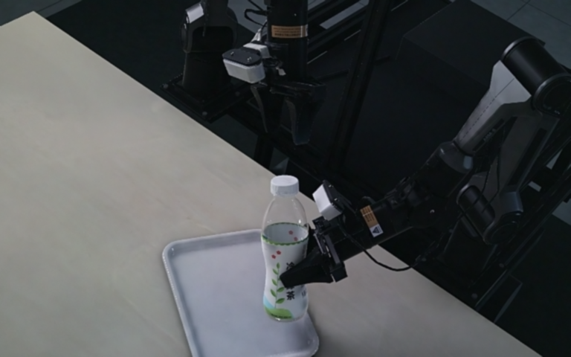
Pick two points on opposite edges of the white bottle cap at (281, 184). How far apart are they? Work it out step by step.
True span ~ 4.0 cm
Edge pixels: (270, 184), (298, 184)
Apparent span = 298 - 270 = 28 px
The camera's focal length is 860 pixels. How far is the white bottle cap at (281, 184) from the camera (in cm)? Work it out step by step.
Depth = focal length * true span / apparent span = 860 * 4.0 / 28 = 122.9 cm
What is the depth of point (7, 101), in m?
1.594
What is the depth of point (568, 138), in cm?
179.2
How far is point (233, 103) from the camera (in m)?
1.678
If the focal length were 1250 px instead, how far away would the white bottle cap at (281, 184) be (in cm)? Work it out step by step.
Depth = focal length * true span / apparent span = 1250 * 4.0 / 28 = 178.6 cm
